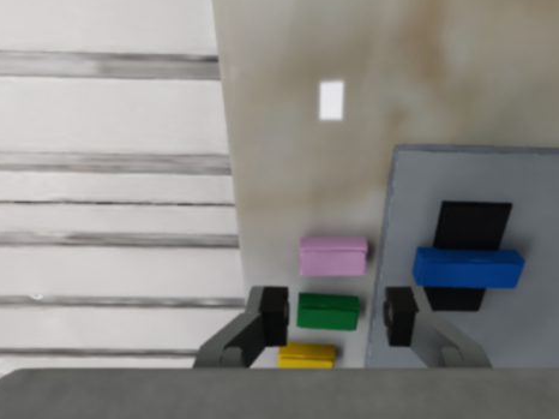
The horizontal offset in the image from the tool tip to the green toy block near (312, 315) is 0.4 inches left.
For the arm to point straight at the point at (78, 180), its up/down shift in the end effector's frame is 1.5 inches up.
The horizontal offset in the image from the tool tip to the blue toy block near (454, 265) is 2.1 inches right.
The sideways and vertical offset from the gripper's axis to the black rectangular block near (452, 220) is 2.1 inches right and 0.9 inches up.
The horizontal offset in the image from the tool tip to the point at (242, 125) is 1.5 inches left.
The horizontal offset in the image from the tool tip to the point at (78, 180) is 4.5 inches left.
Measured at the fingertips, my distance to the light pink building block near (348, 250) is 1.0 inches.
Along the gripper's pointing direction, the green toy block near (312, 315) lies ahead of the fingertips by 0.8 inches.
